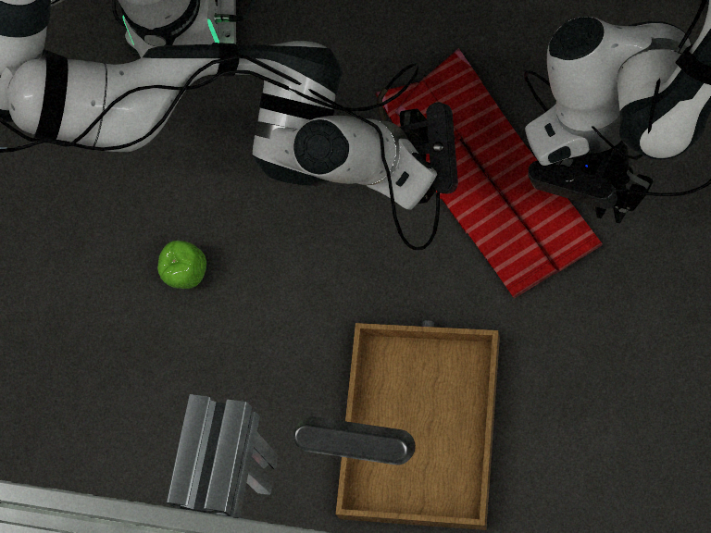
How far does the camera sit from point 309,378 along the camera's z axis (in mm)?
2199

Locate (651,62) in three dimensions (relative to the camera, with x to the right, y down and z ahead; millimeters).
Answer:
(360, -248, 1782)

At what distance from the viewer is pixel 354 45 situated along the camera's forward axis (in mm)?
2383

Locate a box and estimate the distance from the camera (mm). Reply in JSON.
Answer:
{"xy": [401, 388], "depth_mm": 2169}

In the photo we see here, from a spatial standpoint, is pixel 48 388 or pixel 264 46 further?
pixel 48 388

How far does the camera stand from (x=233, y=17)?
2.37m

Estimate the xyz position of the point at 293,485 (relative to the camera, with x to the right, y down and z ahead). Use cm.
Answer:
(-9.2, 32.1, 214.6)

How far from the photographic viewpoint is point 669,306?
84.91 inches

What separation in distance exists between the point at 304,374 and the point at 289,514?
8.37 inches

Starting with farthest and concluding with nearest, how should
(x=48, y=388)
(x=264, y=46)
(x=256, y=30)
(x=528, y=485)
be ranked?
(x=256, y=30)
(x=48, y=388)
(x=528, y=485)
(x=264, y=46)

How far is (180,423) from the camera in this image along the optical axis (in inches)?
86.79

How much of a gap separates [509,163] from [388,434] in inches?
49.10

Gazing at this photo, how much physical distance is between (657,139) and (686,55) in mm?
114

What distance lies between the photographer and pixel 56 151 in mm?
2396

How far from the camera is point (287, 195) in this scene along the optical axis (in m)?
2.31

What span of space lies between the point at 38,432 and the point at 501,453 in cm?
70.3

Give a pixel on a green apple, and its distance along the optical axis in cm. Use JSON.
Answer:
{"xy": [179, 255], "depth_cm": 221.5}

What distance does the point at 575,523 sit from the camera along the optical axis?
2.07 metres

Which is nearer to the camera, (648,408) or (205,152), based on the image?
(648,408)
